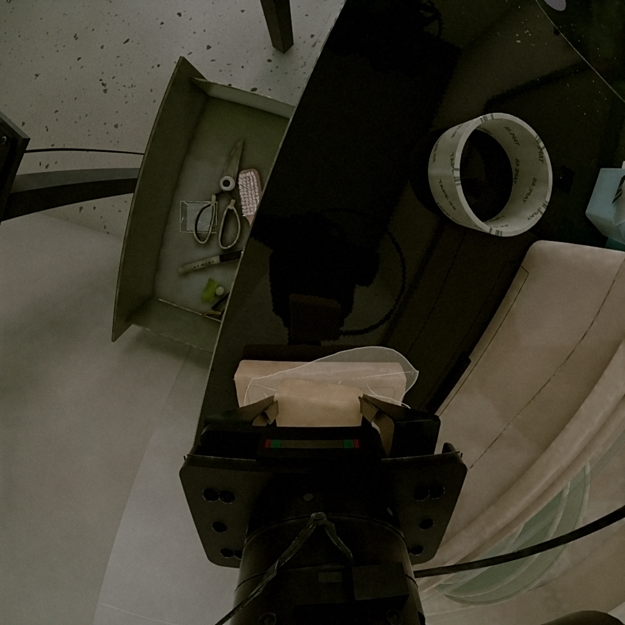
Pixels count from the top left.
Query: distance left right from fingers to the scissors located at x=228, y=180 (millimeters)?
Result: left: 134 mm
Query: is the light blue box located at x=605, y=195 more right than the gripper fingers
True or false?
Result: true
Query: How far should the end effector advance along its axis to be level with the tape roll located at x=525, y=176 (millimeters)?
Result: 21 mm
